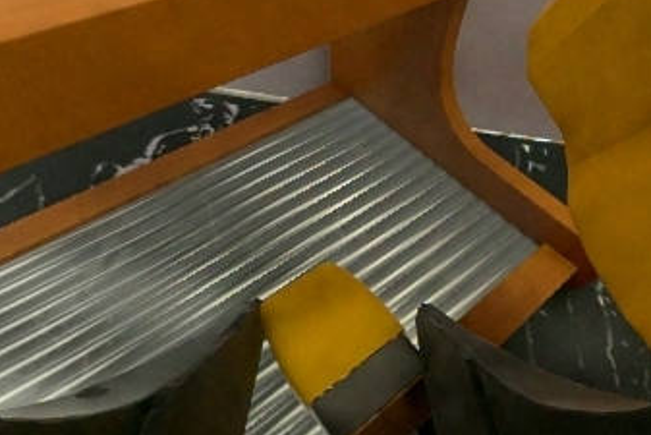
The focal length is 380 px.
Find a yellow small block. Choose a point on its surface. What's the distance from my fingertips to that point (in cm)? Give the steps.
Where the fingertips would meet: pixel (340, 300), depth: about 13.7 cm
Yellow small block: pixel (360, 345), depth: about 12.8 cm
Forward = object depth - fingertip depth = 12.8 - 13.7 = -0.9 cm
Right of the fingertips: about 0.7 cm
Down from the fingertips: about 1.4 cm
Distance = sqrt(forward^2 + right^2 + down^2) = sqrt((-0.9)^2 + 0.7^2 + 1.4^2) = 1.8 cm
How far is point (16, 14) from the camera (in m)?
0.029
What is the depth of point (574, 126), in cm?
4.0
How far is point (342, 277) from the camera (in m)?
0.142
